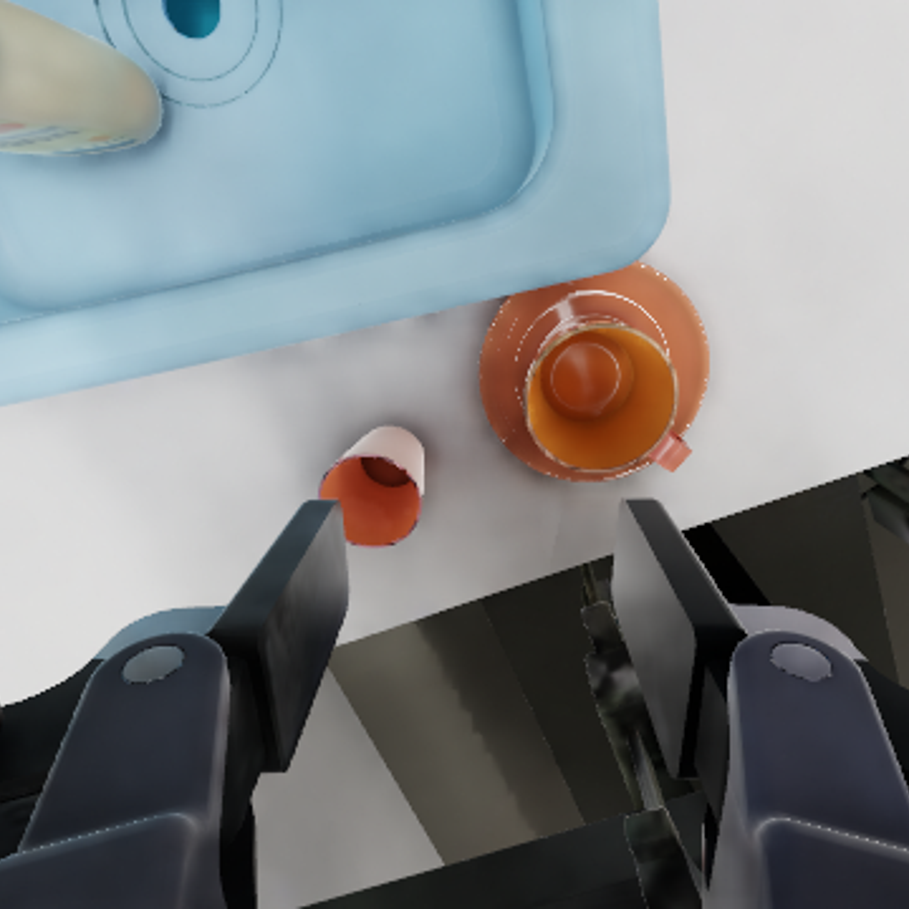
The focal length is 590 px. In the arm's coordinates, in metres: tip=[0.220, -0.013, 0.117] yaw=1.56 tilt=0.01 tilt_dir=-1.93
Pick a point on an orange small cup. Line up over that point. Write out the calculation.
Orange small cup: pixel (390, 508)
Where the gripper would land: (489, 365)
Offset right in the picture: about -0.043 m
Offset up in the picture: about -0.061 m
Picture right, in the arm's axes = (cos(yaw), sin(yaw)) = (cos(1.56), sin(1.56)) = (0.011, 1.000)
Picture up, in the arm's axes = (-sin(yaw), cos(yaw)) = (-1.000, 0.011)
Move = offset right * picture right + offset up * picture up = -0.043 * (0.011, 1.000) + (-0.061) * (-1.000, 0.011) = (0.061, -0.044) m
Target = tip + move = (0.220, -0.013) + (0.061, -0.044) = (0.281, -0.057) m
Length of the move = sqrt(0.061^2 + (-0.044)^2) = 0.075 m
Lined up to begin with (within 0.02 m)? 0.075 >= 0.02, so no
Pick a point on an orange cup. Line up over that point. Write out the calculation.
Orange cup: pixel (602, 407)
Where the gripper would land: (489, 365)
Offset right in the picture: about 0.050 m
Offset up in the picture: about -0.019 m
Picture right, in the arm's axes = (cos(yaw), sin(yaw)) = (cos(1.56), sin(1.56)) = (0.011, 1.000)
Picture up, in the arm's axes = (-sin(yaw), cos(yaw)) = (-1.000, 0.011)
Move = offset right * picture right + offset up * picture up = 0.050 * (0.011, 1.000) + (-0.019) * (-1.000, 0.011) = (0.020, 0.050) m
Target = tip + move = (0.220, -0.013) + (0.020, 0.050) = (0.240, 0.037) m
Length of the move = sqrt(0.020^2 + 0.050^2) = 0.054 m
Lined up to begin with (within 0.02 m)? 0.054 >= 0.02, so no
